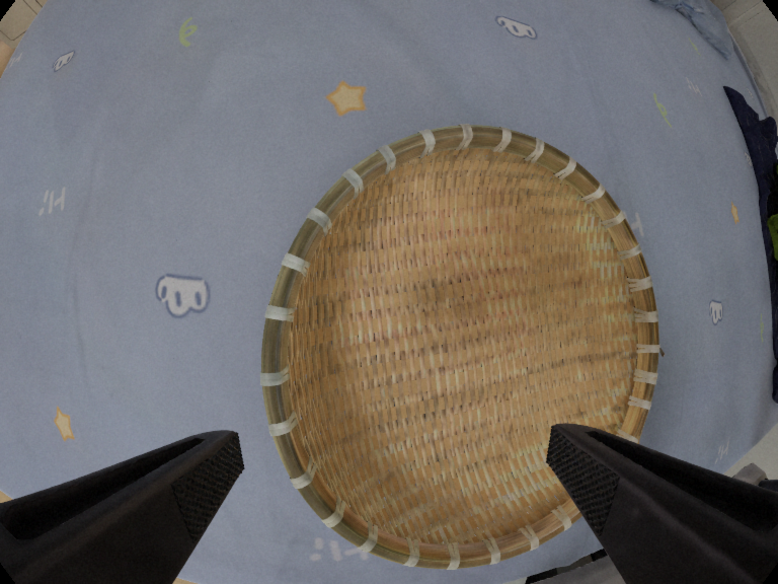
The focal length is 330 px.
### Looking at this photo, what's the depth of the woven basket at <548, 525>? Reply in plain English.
Around 163 mm.

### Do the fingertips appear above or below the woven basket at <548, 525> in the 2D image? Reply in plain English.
In the 2D image, the fingertips are above the woven basket at <548, 525>.

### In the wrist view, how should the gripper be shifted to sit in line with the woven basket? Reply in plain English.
Move 107 mm right and 125 mm down to align with the woven basket.

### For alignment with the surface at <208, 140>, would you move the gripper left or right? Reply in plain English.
Confirmed: left.

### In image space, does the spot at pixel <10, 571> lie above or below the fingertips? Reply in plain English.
In the image, the spot at pixel <10, 571> is below the fingertips.

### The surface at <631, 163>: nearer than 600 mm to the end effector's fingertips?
Yes

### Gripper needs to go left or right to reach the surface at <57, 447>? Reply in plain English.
It's left for the surface at <57, 447>.

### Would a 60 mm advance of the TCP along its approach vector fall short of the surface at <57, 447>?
Yes

